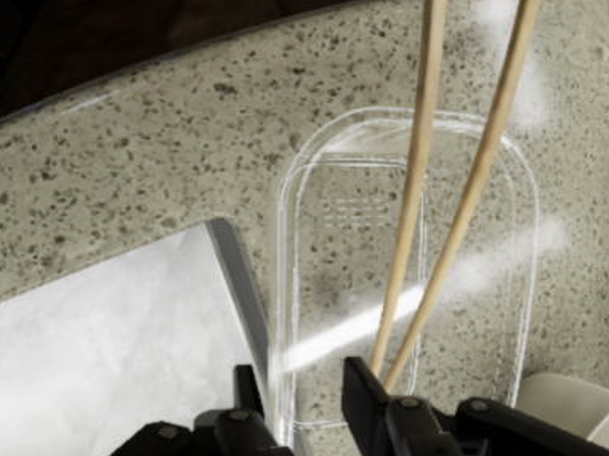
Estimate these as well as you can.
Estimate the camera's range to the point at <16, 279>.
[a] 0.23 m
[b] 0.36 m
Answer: [a]
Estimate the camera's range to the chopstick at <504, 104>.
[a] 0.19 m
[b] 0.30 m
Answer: [a]
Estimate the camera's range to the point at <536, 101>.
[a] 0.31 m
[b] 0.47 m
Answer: [a]
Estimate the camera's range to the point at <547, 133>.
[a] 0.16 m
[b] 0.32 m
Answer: [b]
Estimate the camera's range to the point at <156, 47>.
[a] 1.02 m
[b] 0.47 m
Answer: [a]
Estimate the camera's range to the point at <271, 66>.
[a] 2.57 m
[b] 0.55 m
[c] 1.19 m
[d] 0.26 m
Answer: [d]
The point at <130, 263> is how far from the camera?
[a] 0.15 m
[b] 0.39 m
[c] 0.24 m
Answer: [b]
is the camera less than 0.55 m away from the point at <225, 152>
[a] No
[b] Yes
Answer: [b]
